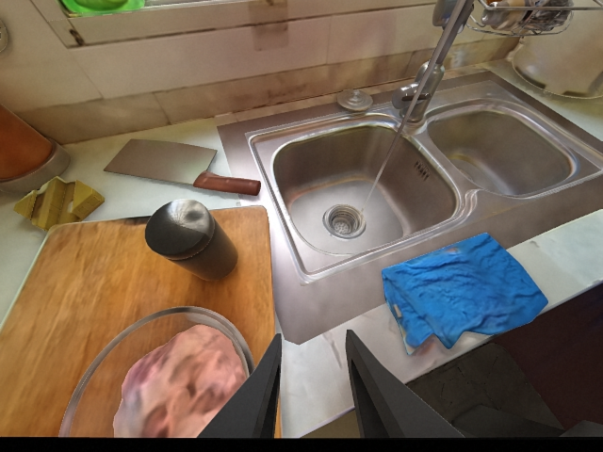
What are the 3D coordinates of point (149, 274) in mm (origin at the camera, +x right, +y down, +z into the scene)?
(-198, 63, 280)

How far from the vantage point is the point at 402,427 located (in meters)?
0.062

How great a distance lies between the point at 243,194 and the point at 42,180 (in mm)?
351

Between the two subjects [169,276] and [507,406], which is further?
[507,406]

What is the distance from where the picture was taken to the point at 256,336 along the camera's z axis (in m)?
0.246

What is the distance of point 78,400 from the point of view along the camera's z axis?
174 mm

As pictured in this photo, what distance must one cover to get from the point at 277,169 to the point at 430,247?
1.105 ft

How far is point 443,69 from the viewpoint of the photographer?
41.3cm

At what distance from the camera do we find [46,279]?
0.904ft

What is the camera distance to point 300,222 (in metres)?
0.564

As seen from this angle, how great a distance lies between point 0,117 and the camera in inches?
12.49

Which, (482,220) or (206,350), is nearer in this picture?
(206,350)

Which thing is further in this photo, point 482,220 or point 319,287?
point 482,220

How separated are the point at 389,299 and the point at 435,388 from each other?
656 millimetres

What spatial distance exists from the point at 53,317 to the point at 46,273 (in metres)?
0.066

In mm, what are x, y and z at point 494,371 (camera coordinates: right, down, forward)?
(640, 483, 714)

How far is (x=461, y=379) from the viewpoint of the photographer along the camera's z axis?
0.702m
